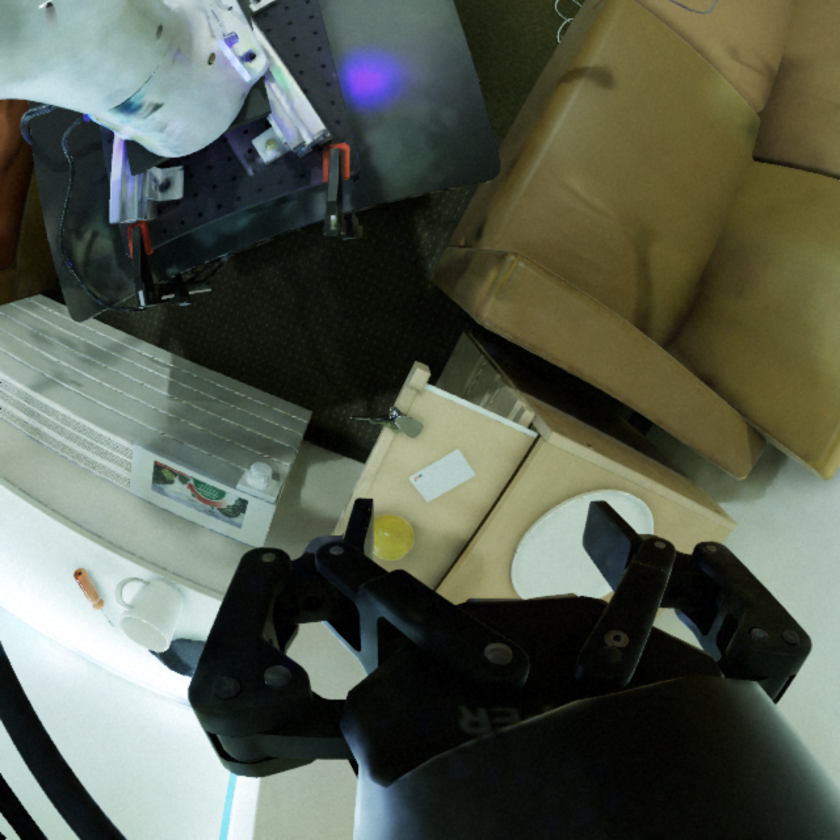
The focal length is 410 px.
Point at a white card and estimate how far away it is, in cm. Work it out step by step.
Position in the image: (436, 477)
Opposite edges: (417, 490), (467, 461)
Size in the image = √((467 − 417)² + (490 − 461)²) = 58 px
Real size ≈ 8.6 cm
Depth = focal length × real size / size in the image = 410 × 8.6 / 58 = 60.8 cm
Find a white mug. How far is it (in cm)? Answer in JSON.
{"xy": [152, 600], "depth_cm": 51.2}
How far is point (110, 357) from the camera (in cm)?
82.8
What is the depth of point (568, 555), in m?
0.640
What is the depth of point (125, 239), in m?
0.382
